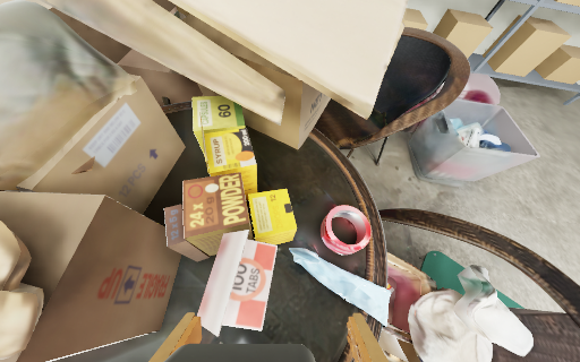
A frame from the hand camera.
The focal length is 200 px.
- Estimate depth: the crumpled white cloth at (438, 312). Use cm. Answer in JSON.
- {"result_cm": 53.5}
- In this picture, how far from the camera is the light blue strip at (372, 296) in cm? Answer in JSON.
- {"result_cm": 38.3}
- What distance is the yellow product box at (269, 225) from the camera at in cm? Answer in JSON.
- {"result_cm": 36.8}
